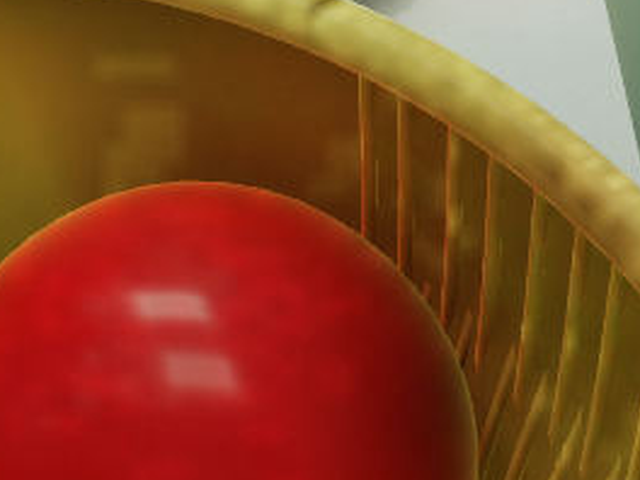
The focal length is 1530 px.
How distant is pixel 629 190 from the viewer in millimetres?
167

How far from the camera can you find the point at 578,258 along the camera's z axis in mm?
177

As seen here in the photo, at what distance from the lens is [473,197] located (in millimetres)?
193

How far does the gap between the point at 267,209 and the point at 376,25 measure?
0.027m

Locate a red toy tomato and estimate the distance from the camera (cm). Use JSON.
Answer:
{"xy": [144, 478], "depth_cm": 17.2}

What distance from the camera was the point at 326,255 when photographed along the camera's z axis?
0.185 metres

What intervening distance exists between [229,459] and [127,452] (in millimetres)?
12

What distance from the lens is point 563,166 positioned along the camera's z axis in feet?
0.560

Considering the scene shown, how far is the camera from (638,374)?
0.179m

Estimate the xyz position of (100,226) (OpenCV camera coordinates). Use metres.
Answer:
(-0.027, -0.002, 0.187)

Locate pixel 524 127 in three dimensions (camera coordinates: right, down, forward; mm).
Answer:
(23, -13, 175)

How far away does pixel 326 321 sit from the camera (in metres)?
0.178

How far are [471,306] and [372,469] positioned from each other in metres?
0.037

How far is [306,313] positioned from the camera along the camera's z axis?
0.581ft
